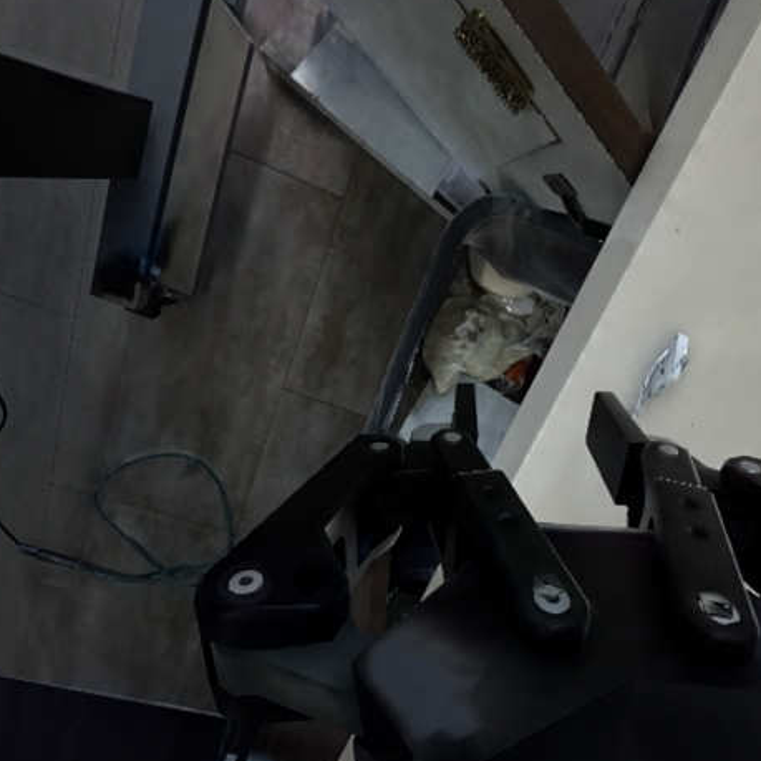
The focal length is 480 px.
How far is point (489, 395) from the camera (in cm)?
76.3
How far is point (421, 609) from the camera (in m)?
0.079
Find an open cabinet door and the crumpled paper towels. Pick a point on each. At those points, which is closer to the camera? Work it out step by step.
Open cabinet door: at (423, 14), depth ≈ 29.6 cm
Crumpled paper towels: at (499, 353), depth ≈ 71.7 cm
Comparison: 29.6 < 71.7
Answer: open cabinet door
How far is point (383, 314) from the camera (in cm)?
109.4
